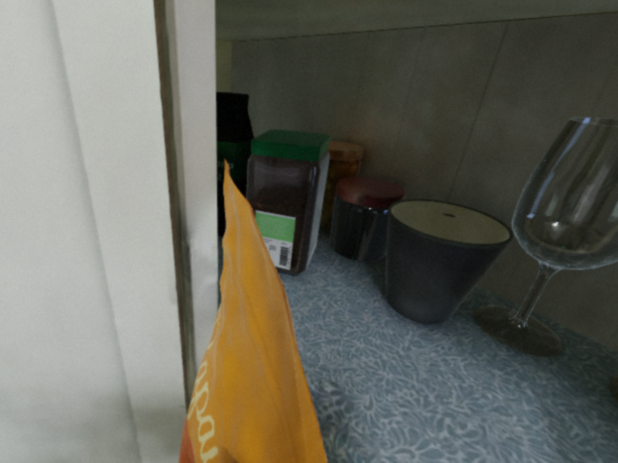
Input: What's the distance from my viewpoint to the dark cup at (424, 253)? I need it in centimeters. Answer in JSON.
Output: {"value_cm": 30.3}
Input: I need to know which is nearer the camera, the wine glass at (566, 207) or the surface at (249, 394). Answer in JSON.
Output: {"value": "surface at (249, 394)"}
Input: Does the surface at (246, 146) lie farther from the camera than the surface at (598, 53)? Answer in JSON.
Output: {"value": true}
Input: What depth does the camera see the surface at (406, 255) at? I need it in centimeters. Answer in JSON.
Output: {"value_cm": 31.6}
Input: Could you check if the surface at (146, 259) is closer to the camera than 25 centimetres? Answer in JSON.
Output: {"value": true}
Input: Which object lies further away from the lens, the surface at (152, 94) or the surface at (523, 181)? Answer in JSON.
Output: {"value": "surface at (523, 181)"}
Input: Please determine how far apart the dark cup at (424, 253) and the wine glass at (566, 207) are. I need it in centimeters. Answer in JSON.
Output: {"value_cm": 9.7}
